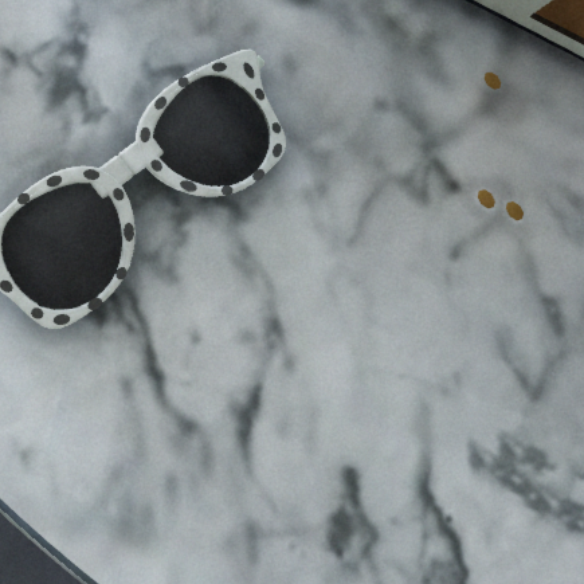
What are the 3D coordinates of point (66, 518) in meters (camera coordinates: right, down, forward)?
(-0.074, 0.072, 0.278)

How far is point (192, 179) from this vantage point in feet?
0.91

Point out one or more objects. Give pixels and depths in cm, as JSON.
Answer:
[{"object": "white polka-dot sunglasses", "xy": [66, 254], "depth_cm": 26.5}]

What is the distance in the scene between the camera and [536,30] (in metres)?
0.32

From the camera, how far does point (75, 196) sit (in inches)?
10.41

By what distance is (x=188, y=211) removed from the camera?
29.8 cm

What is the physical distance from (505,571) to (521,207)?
0.405ft

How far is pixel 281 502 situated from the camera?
0.29 meters

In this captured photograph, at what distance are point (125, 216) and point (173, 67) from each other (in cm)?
7.1

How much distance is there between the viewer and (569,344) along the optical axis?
0.32m

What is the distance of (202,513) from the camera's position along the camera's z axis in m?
0.29

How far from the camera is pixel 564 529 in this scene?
1.004 feet

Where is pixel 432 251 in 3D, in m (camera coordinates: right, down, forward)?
(0.050, -0.016, 0.312)
